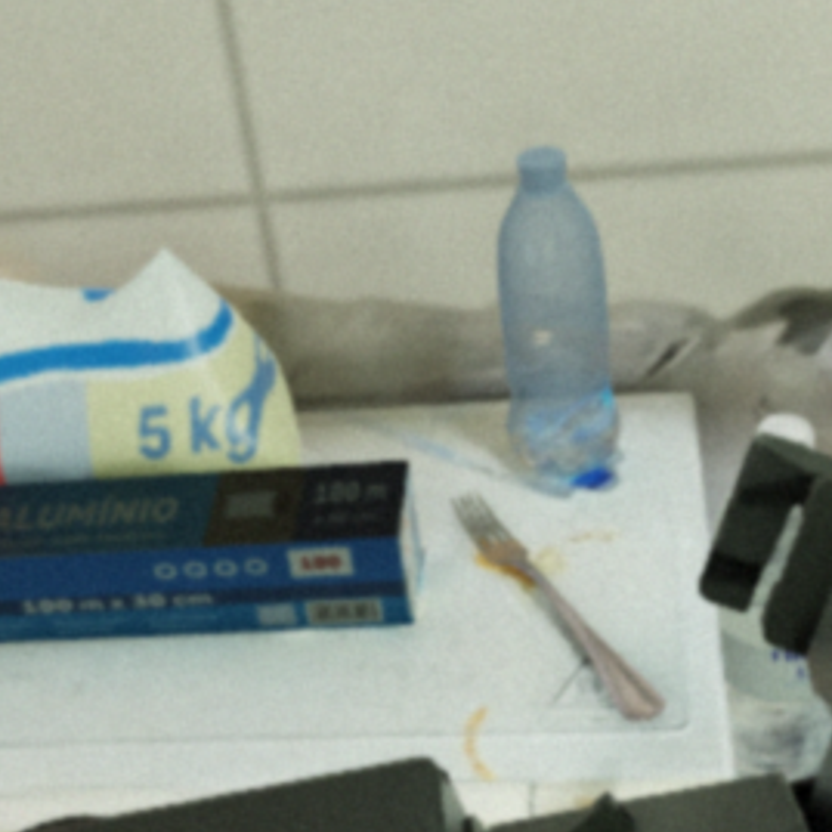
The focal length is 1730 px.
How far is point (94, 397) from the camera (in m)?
1.03
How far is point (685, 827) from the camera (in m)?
0.53
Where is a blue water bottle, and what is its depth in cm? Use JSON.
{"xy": [548, 304], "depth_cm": 98.6}
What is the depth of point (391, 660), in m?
0.95
